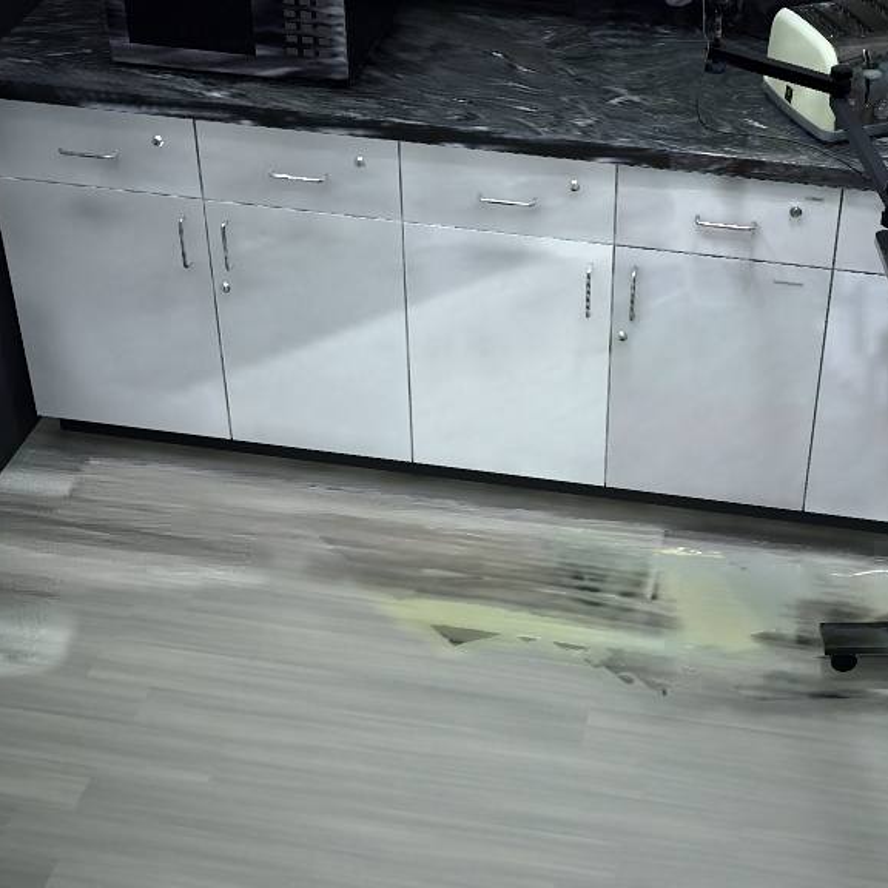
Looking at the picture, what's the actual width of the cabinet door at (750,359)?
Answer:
The cabinet door at (750,359): about 1.3 feet.
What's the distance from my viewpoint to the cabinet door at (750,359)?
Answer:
10.8 feet.
